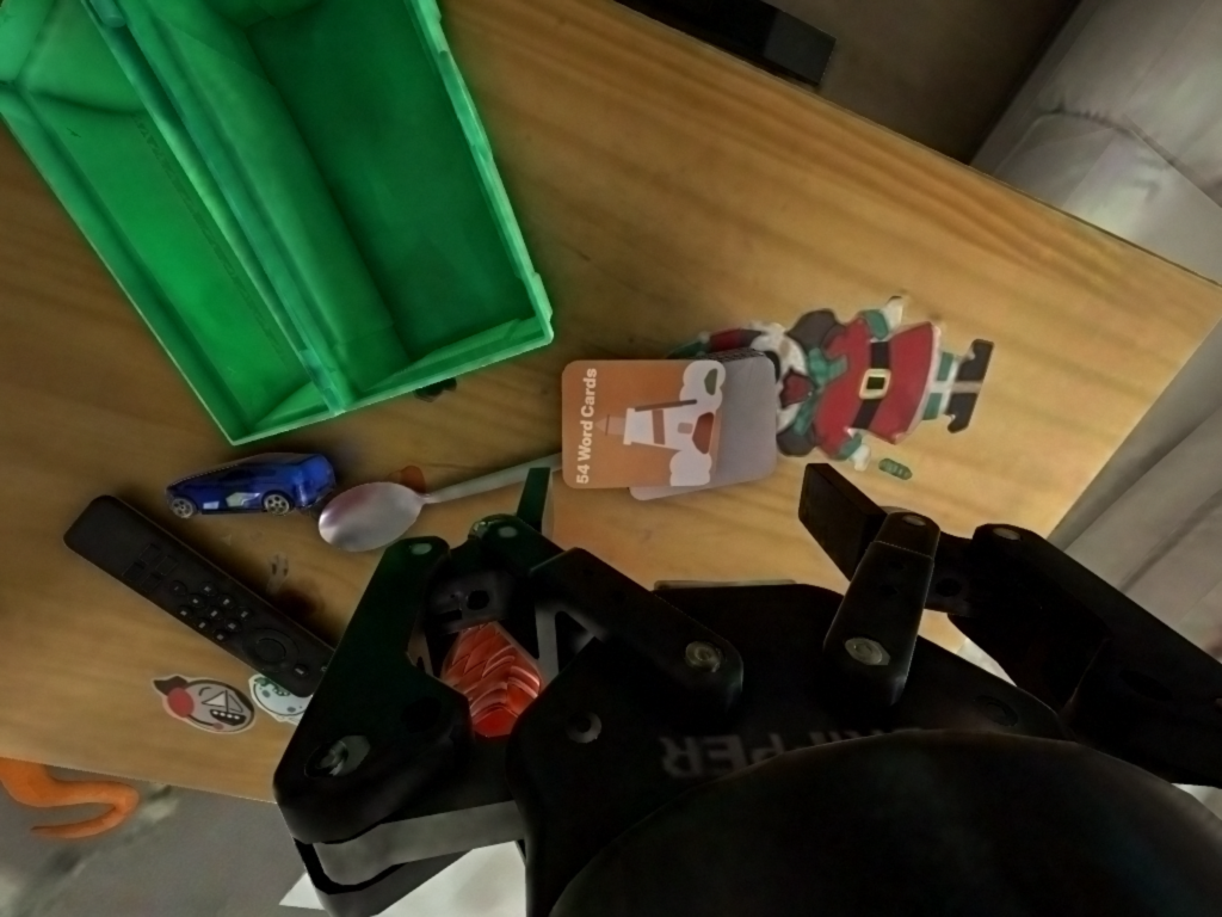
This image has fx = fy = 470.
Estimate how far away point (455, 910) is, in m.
0.236
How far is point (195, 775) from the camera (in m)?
0.323
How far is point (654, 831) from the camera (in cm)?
3.9
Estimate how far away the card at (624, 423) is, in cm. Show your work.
Real size ≈ 7.0 cm
Endpoints: (562, 423), (720, 423)
Size in pixels = 720 - 562 = 158 px
Depth = focal length * real size / size in pixels = 470 * 7.0 / 158 = 20.8 cm
